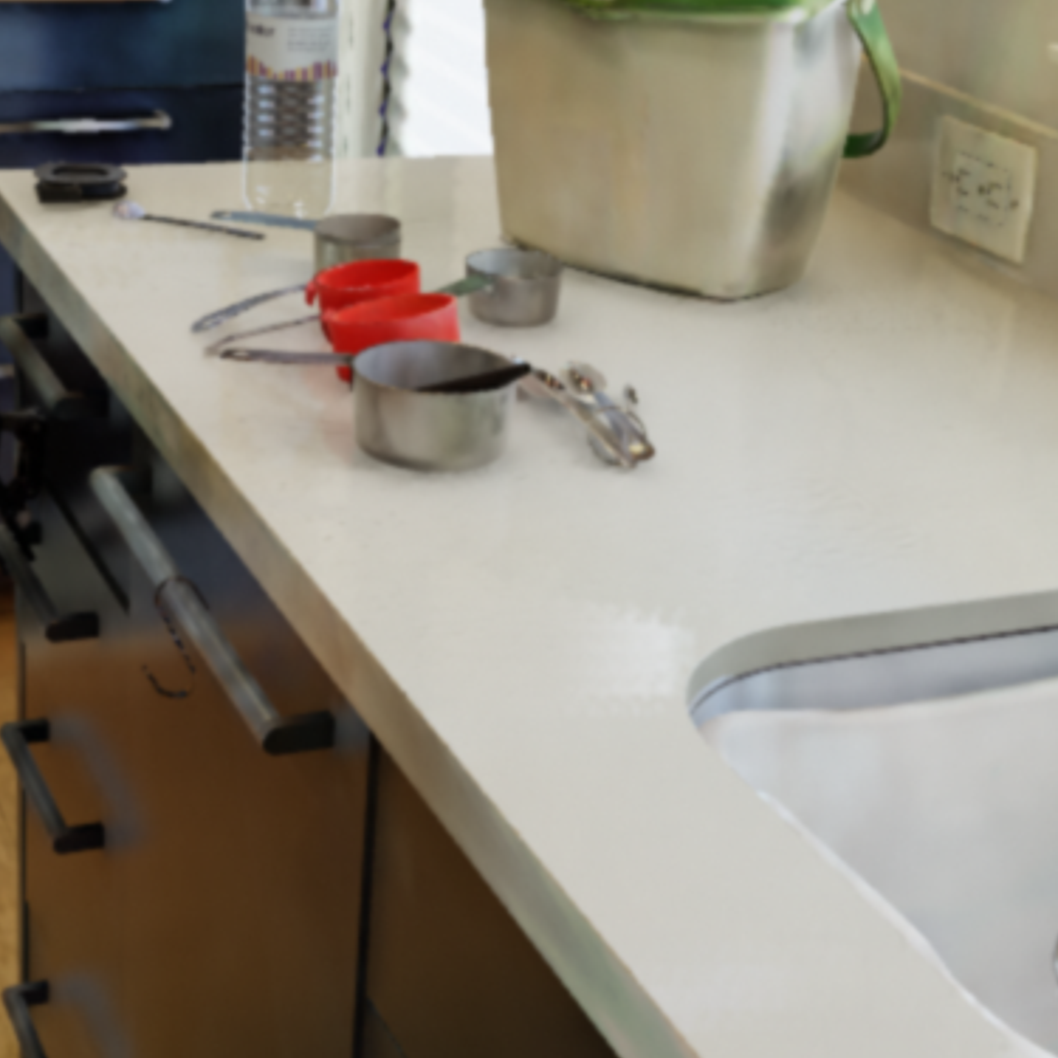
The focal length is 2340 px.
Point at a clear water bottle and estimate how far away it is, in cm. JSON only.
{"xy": [283, 153], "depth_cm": 158.8}
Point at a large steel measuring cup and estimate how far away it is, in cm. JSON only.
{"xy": [373, 385], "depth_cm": 117.7}
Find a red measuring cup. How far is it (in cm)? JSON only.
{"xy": [418, 311], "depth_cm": 133.5}
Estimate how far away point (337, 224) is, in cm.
149.6
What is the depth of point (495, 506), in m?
1.155
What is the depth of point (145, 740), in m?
1.429
